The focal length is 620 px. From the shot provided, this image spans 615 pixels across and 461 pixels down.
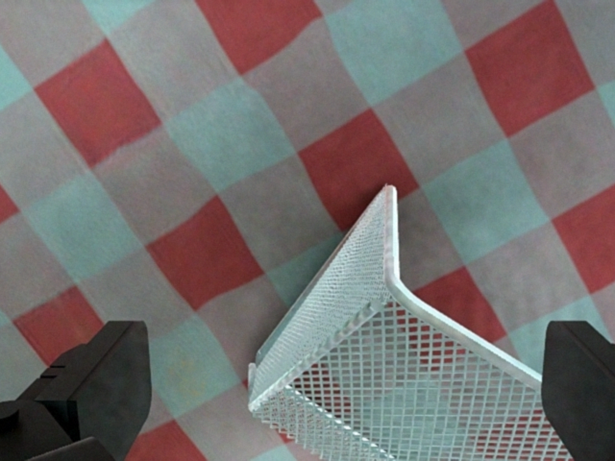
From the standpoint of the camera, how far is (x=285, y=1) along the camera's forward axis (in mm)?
252

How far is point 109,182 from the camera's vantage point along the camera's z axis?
0.928ft

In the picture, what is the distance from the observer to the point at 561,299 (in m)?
0.28

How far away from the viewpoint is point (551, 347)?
12.8 cm

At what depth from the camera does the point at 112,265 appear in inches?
11.60

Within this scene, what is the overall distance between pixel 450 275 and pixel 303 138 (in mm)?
90

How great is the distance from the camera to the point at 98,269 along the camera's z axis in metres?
0.30

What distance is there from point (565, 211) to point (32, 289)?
0.25 meters

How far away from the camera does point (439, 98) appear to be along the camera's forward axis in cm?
25.7

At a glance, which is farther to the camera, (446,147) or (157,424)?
(157,424)

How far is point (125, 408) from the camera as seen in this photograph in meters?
0.12

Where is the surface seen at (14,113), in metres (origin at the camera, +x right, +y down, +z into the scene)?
(-0.129, -0.051, 0.278)

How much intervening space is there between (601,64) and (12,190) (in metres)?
0.26

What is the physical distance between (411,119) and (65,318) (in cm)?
19.0

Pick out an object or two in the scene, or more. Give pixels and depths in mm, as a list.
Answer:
- white wire mesh basket (292, 326): 278 mm

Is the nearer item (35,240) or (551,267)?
(551,267)

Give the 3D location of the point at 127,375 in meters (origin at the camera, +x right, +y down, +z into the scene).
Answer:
(-0.035, 0.028, 0.121)

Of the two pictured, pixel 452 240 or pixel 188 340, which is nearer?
pixel 452 240
